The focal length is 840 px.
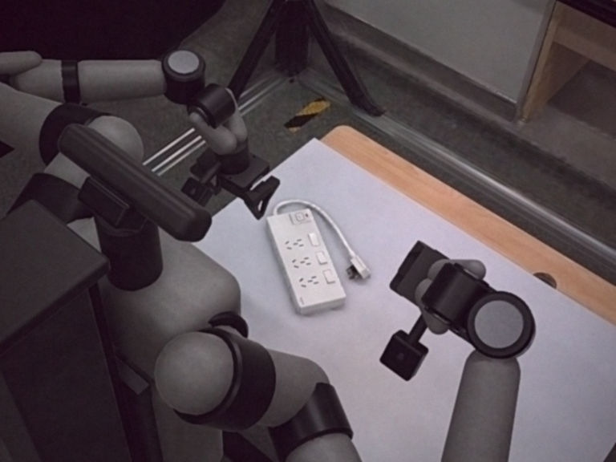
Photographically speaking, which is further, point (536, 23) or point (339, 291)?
point (536, 23)

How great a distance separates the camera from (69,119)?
1.00 meters

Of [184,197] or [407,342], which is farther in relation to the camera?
[407,342]

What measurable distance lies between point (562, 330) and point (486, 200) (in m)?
1.06

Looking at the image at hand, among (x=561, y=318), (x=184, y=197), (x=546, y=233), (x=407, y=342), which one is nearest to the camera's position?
(x=184, y=197)

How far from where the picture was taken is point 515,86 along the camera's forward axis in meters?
2.62

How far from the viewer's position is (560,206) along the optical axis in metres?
2.49

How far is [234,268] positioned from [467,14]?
1436mm

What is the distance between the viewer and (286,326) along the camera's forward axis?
56.70 inches

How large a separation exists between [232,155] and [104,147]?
472 millimetres

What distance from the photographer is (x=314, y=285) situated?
1469 millimetres

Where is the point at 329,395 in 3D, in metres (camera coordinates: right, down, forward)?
(0.024, 0.182, 0.927)

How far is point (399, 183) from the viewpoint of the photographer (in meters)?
1.70

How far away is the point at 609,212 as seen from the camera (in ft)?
8.15

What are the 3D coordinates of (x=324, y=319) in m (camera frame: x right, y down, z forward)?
(0.029, 0.154, 1.454)

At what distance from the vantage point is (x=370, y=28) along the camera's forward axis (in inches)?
114.10

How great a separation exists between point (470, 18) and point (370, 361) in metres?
1.52
